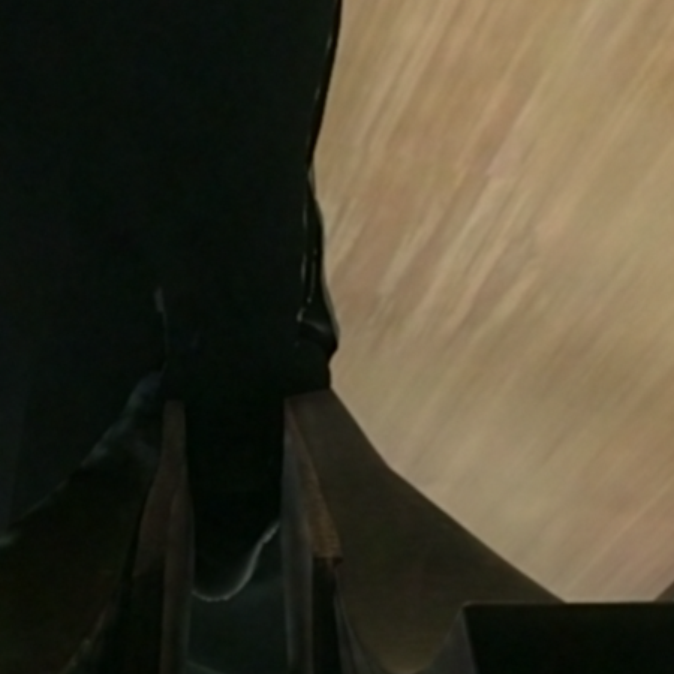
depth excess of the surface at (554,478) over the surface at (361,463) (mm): 209
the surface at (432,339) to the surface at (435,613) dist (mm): 194
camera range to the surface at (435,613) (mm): 80
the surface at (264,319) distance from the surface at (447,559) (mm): 45
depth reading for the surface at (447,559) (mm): 92
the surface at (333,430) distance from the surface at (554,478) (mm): 210
